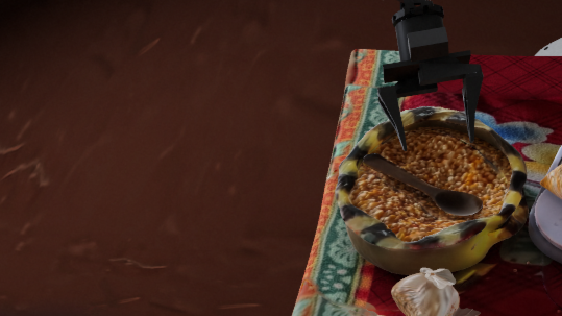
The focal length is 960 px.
**Question:** Give me the depth of pixel (409, 196). In feet, please.
**Answer:** Around 4.3 ft

**Question:** What's the z-distance of pixel (273, 272) from the camera, in feet?
**Answer:** Around 7.5 ft

**Question:** Judge whether the dark brown spoon @ (458, 202) lies more than 9 ft away from the camera.
**Answer:** No

**Question:** In terms of distance from the camera, by what margin does pixel (145, 253) exceed pixel (481, 164), in feet?
**Answer:** Around 3.5 ft

**Question:** How far is pixel (294, 126) from where the picture was taken, in feet?
**Answer:** Around 8.9 ft

